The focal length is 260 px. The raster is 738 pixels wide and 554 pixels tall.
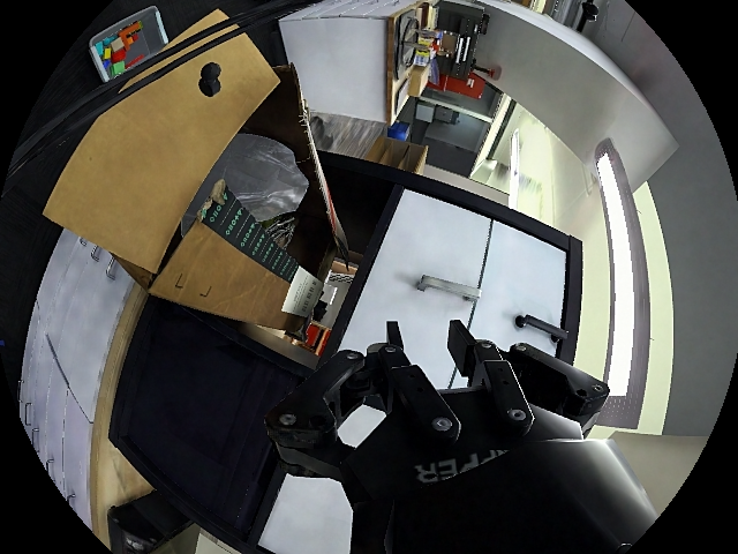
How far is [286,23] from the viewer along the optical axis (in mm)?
1015

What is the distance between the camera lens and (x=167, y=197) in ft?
0.50

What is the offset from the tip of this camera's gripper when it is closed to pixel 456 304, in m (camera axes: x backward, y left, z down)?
(-0.199, -0.093, 0.002)

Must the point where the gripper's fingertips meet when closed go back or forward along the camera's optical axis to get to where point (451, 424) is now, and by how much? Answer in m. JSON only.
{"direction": "back", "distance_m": 0.103}

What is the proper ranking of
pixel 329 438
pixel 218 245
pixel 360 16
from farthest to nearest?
pixel 360 16, pixel 218 245, pixel 329 438

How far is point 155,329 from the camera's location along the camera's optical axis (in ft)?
1.24

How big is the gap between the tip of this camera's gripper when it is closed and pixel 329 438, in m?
0.11

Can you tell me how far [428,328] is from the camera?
0.36 meters

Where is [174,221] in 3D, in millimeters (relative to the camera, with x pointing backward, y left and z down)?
(-164, 155, -45)

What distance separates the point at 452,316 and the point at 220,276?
0.31m

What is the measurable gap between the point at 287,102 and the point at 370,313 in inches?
12.18

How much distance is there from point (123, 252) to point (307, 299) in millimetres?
383

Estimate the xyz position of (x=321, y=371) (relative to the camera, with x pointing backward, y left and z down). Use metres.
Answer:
(-0.102, 0.020, 0.039)

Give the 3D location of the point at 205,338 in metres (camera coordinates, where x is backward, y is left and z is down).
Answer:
(-0.374, 0.278, 0.105)

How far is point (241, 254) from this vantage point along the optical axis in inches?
10.30

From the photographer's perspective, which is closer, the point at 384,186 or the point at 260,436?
the point at 260,436

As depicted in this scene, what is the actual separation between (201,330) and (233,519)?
349 millimetres

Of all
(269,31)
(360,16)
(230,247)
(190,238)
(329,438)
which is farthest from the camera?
(269,31)

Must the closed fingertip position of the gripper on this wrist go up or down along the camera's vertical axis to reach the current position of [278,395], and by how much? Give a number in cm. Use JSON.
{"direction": "down", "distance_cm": 13.8}

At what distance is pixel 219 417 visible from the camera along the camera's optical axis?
0.33m

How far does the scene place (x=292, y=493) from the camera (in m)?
0.28

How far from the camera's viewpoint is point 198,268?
0.20 m

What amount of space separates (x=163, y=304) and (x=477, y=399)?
21.08 inches

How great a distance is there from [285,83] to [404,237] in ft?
0.93

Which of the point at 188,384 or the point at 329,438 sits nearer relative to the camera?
the point at 329,438

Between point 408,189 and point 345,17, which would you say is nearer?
point 408,189

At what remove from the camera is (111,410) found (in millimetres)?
297
